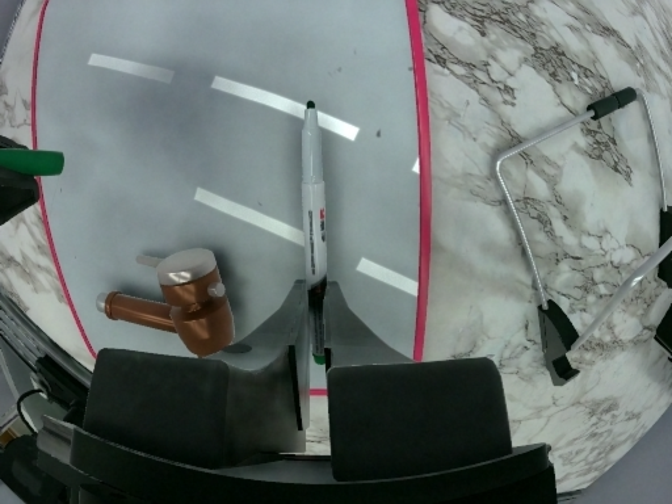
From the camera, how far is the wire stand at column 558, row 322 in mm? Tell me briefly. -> Roughly 144 millimetres from the viewpoint.
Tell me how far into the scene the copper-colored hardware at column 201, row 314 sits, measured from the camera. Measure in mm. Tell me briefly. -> Around 134 millimetres.
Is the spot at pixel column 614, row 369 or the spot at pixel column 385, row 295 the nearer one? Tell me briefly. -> That would be the spot at pixel column 385, row 295.
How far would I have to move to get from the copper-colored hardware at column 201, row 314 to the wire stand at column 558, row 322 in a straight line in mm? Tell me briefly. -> About 208 millimetres apart.
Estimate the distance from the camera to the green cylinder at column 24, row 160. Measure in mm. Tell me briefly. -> It's 63 millimetres away.
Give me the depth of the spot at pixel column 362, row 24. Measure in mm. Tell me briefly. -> I'd estimate 113 millimetres.
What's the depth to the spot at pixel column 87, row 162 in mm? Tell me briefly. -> Approximately 138 millimetres.
